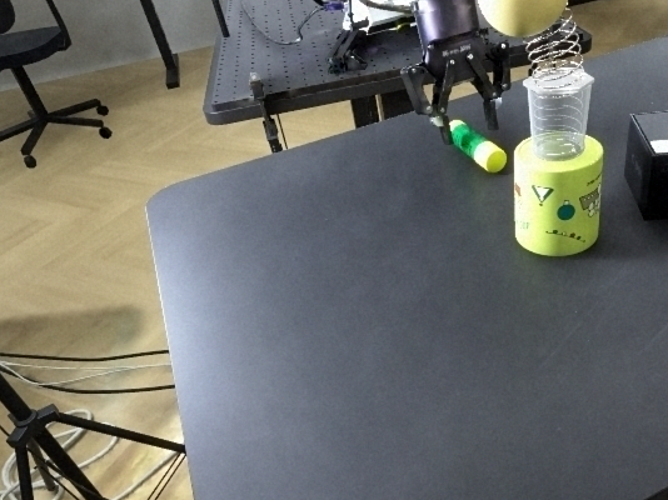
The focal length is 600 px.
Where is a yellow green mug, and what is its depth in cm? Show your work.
Position in the image: (566, 193)
Edge pixels: (515, 195), (600, 195)
Size in the image = 600 - 515 = 85 px
Actual size ~ 8.1 cm
Depth = focal length * actual size / size in the image = 600 * 8.1 / 85 = 57.2 cm
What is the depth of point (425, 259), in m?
0.62
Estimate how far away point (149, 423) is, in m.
1.48
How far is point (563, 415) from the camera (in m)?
0.45
